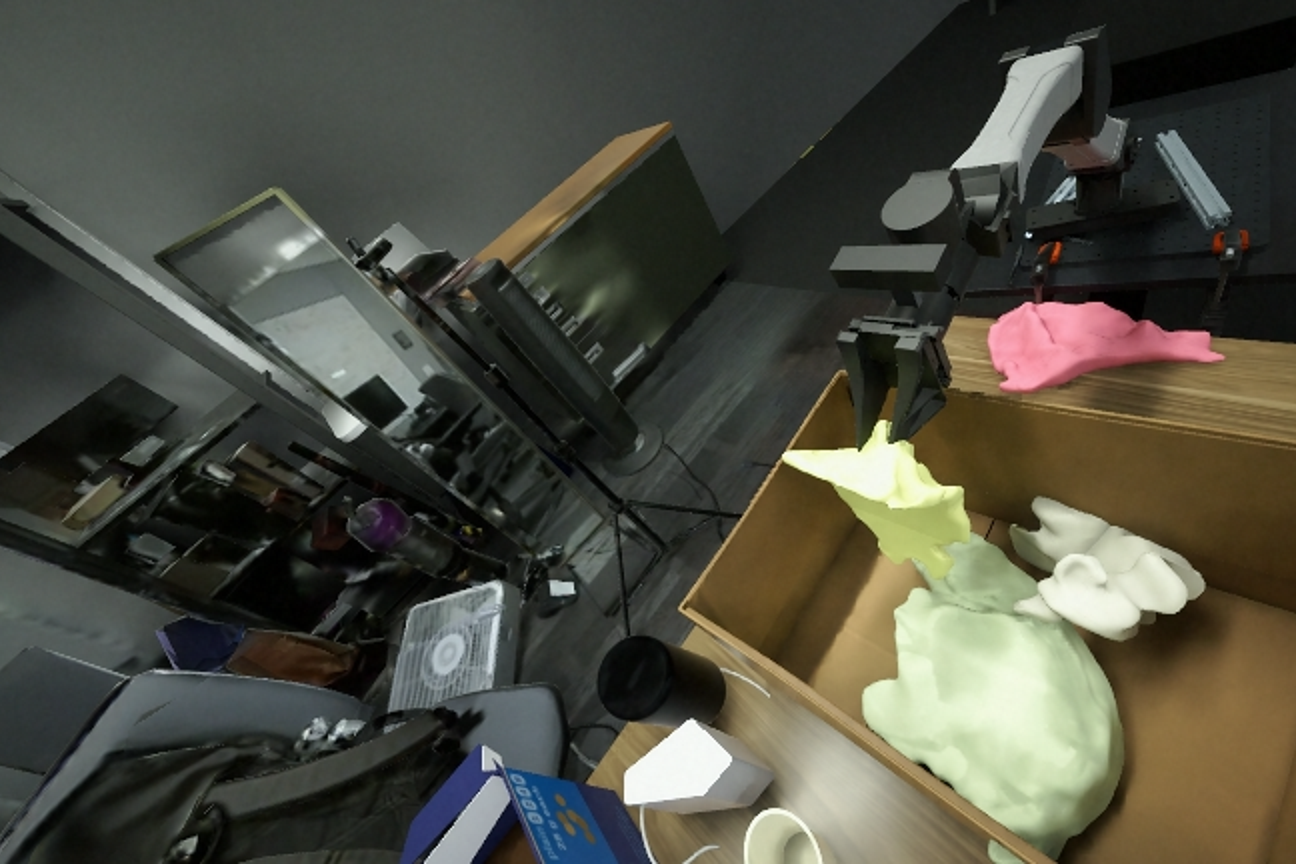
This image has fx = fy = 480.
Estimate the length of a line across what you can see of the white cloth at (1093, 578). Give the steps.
True span: about 19.0 cm
Edges: (1014, 548), (1177, 611)
Apparent span = sqrt((1177 - 1014)^2 + (611 - 548)^2) = 175 px
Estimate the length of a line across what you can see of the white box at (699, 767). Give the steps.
True span: about 16.4 cm
Edges: (632, 767), (768, 767)
Apparent span = 768 - 632 = 136 px
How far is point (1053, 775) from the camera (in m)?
0.43
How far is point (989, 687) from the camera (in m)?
0.49
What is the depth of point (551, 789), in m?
0.56
